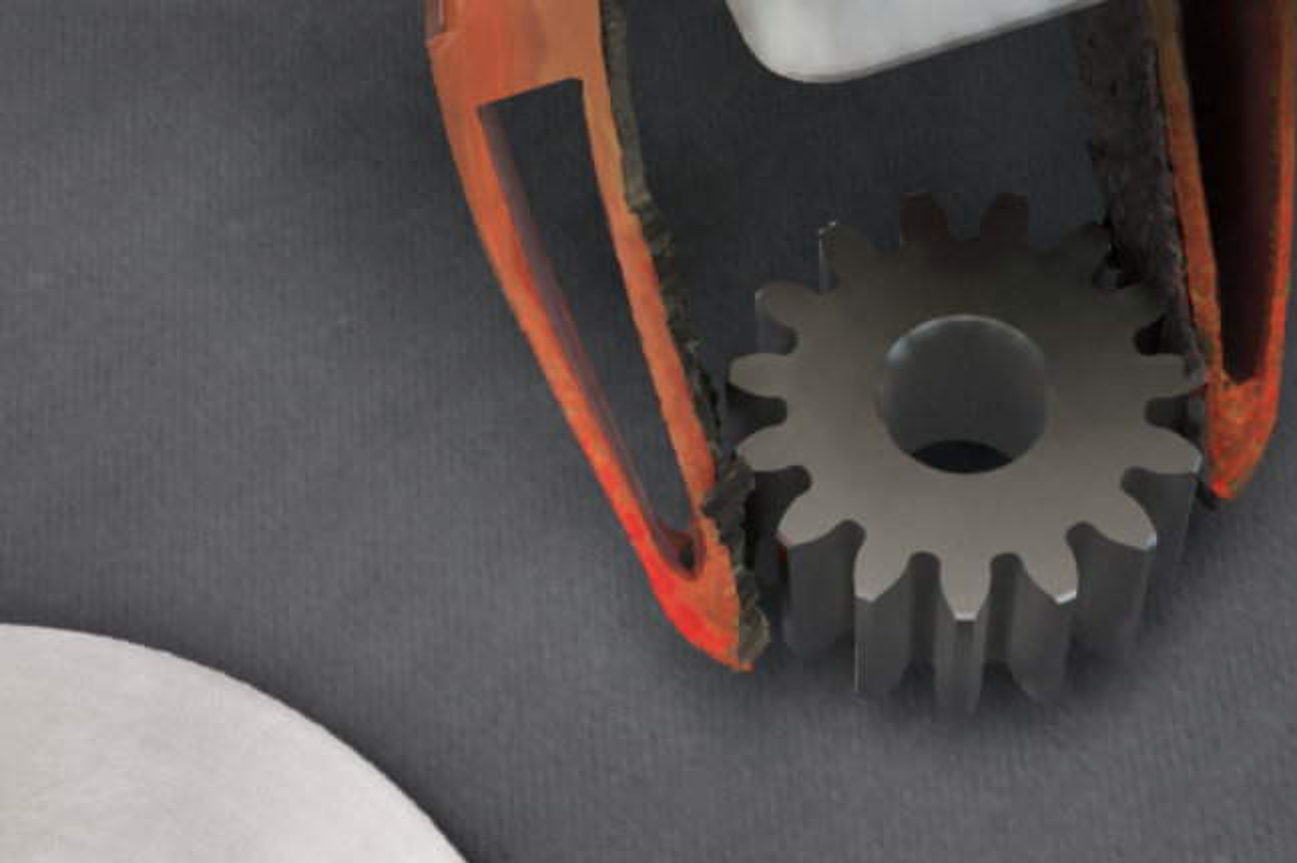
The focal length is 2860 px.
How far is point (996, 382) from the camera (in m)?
0.264
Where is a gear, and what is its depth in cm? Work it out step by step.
Position in the image: (886, 540)
Edge pixels: (966, 239), (966, 717)
Size in pixels = 717 - 239 = 478 px
Real size: about 4.3 cm
Depth = focal length * real size / size in pixels = 2860 * 4.3 / 478 = 25.7 cm
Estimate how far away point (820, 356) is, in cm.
25.4
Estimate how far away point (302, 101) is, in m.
0.327
